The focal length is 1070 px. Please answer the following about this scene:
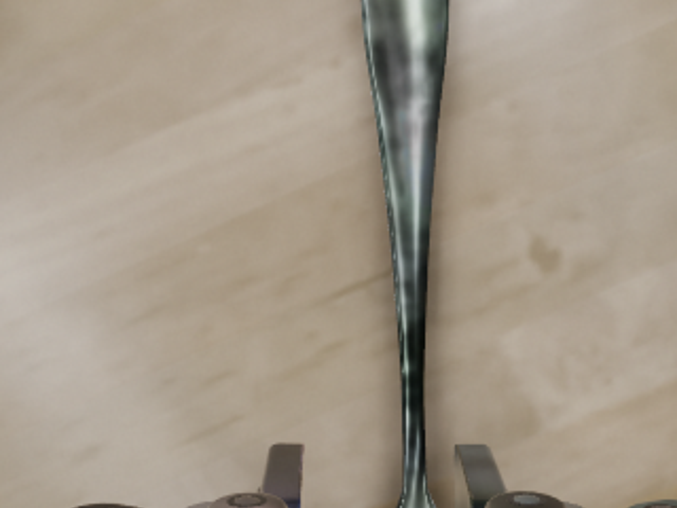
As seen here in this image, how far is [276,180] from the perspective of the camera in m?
0.26

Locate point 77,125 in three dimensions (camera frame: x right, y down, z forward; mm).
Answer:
(-62, -30, 257)

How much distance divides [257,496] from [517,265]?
0.395 feet

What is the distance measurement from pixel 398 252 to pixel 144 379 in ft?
0.23

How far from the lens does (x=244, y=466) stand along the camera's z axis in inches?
10.38

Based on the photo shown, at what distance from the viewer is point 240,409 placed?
0.26 meters

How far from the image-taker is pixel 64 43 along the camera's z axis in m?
0.26

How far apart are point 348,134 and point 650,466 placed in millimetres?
110

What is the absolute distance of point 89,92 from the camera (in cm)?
25.6

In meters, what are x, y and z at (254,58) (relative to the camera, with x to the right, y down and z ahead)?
(-0.020, -0.046, 0.254)

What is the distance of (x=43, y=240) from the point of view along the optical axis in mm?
259

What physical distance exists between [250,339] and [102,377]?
0.124ft

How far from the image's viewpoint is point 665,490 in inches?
10.29

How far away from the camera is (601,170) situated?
0.834 feet

